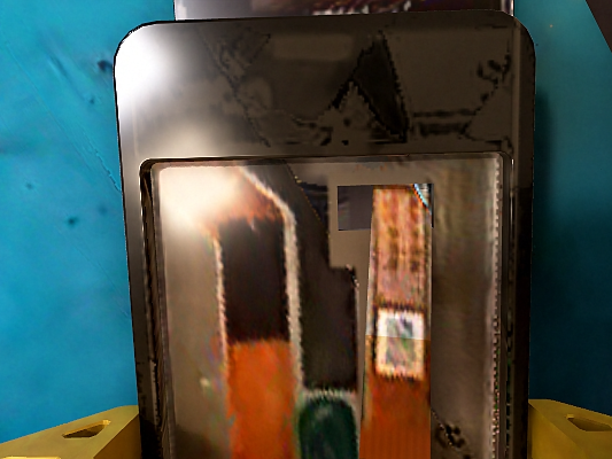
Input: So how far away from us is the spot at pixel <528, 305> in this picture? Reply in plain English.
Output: About 0.080 m from the camera.
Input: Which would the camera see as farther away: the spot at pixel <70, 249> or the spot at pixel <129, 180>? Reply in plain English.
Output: My answer is the spot at pixel <70, 249>.
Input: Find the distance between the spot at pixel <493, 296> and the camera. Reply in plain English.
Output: It's about 0.084 m away.
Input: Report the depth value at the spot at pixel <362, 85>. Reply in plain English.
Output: Its depth is about 0.078 m.
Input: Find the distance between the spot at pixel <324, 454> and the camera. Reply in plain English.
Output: Approximately 0.089 m.
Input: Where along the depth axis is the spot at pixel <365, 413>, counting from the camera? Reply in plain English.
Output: It's about 0.072 m away.
